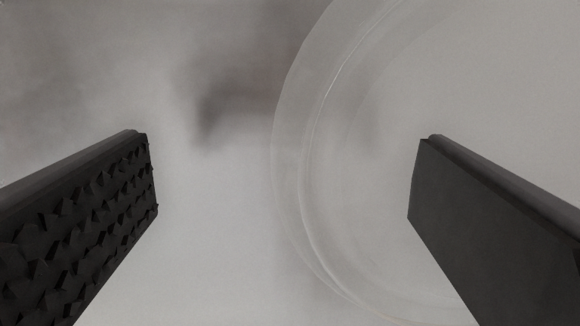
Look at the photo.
Query: Let me check the distance from the spot at pixel <452, 234> to the spot at pixel <552, 322>. Answer in cm. Format: JSON
Result: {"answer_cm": 2.6}
Query: The spot at pixel <452, 234> or the spot at pixel <552, 322>: which one is farther away from the camera? Format: JSON
Result: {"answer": "spot at pixel <452, 234>"}
Query: Does the camera see the spot at pixel <498, 181> from a shorter distance than the spot at pixel <423, 239>? Format: JSON
Result: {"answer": true}
